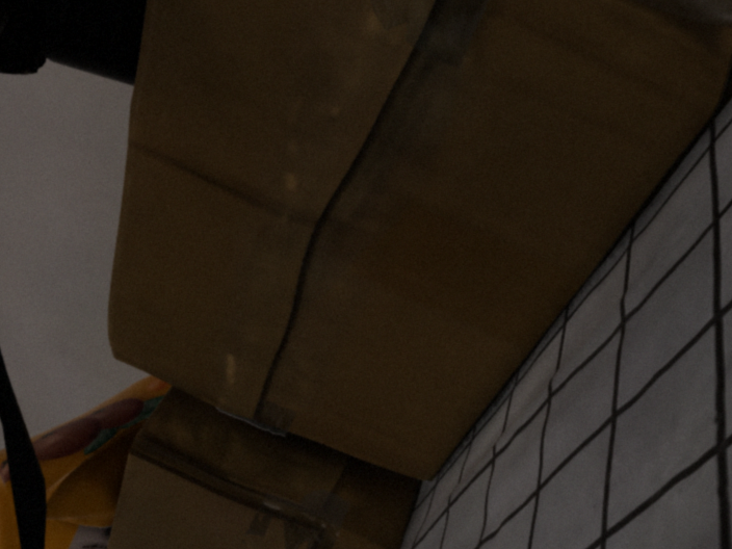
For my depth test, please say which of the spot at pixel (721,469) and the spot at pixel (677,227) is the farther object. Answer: The spot at pixel (677,227).
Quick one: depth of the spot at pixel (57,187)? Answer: It's 0.610 m away.
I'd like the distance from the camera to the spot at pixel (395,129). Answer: Depth: 0.275 m.
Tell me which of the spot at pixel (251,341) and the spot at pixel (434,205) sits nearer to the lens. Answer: The spot at pixel (434,205) is nearer.
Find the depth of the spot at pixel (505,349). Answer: It's roughly 0.335 m from the lens.
